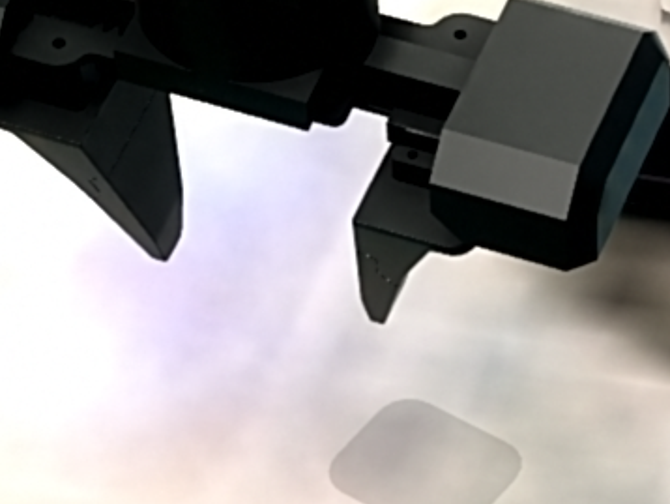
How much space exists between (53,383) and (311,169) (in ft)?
0.318

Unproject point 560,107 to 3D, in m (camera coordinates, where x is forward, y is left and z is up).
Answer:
(1.294, -0.052, 0.033)

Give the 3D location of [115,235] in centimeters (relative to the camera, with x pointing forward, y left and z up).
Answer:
(151.3, 5.9, 0.5)

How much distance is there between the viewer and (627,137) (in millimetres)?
1296

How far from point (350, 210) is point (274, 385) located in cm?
6.3

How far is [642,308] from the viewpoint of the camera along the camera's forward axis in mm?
1470

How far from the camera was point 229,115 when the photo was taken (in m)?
1.538

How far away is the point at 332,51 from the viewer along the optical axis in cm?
129.8

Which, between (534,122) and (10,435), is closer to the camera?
(534,122)

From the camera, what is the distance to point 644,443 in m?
1.438

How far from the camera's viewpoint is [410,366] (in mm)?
1466

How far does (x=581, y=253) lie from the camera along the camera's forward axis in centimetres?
129.5

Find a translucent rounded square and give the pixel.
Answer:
(405, 469)

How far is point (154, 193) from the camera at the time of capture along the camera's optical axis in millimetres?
1379

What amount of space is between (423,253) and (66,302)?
0.662ft

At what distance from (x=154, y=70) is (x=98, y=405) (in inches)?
7.35
